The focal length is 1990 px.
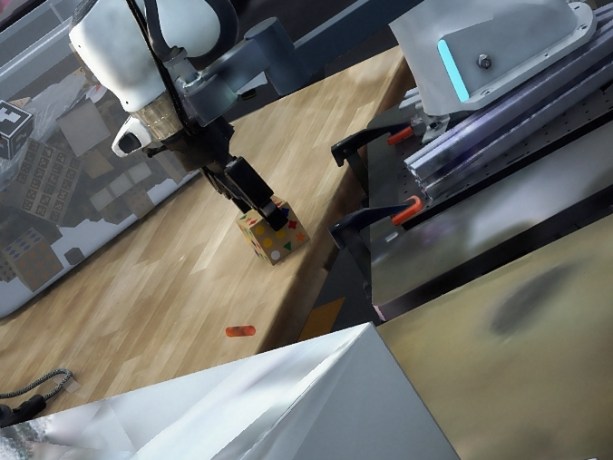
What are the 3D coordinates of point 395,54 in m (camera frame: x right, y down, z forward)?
(0.128, -0.250, 2.852)

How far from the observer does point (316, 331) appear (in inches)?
163.28

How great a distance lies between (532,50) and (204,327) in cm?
49.6

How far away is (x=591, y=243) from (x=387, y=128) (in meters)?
0.774

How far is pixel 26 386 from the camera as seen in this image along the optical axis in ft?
8.155

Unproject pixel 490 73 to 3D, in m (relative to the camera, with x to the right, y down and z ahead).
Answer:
(0.206, -0.176, 2.240)

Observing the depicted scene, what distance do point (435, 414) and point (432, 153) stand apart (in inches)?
26.04

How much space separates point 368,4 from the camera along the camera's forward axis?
1.832m

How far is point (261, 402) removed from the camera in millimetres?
1200

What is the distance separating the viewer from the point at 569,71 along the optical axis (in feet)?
7.301

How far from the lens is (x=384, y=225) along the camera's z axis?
2276 millimetres

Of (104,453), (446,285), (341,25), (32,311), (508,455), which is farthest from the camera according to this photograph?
(32,311)

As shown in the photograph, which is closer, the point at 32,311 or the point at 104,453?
the point at 104,453

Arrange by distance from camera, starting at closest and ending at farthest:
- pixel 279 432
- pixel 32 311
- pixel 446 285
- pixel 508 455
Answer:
1. pixel 279 432
2. pixel 508 455
3. pixel 446 285
4. pixel 32 311

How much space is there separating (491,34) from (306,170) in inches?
18.34

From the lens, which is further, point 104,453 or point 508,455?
point 508,455

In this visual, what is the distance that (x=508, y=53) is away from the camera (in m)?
2.236

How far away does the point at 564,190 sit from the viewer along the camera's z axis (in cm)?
207.9

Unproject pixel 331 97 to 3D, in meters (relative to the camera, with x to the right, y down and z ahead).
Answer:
(0.036, -0.189, 2.843)

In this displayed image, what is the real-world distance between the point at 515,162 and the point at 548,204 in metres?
0.132

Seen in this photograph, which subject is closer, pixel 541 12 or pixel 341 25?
pixel 341 25

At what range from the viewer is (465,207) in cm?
218.9

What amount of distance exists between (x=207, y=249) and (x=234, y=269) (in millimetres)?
126
